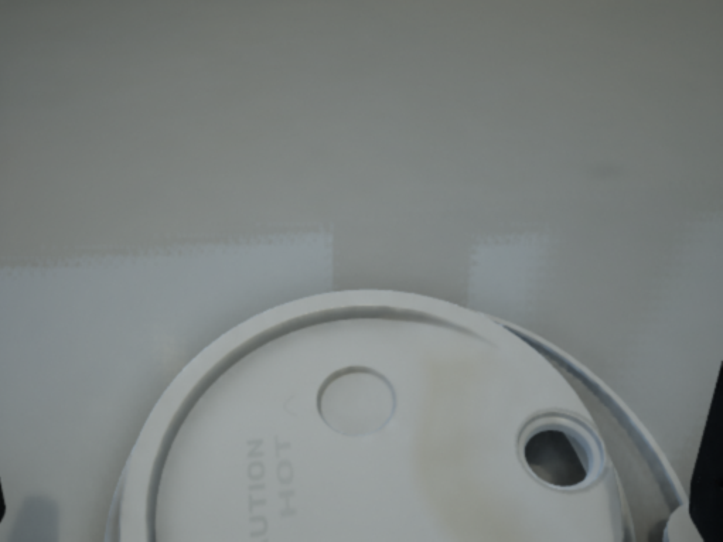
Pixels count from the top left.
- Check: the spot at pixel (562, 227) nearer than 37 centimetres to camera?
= Yes
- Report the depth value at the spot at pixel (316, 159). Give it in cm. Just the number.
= 20
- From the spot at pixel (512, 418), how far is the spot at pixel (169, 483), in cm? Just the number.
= 6
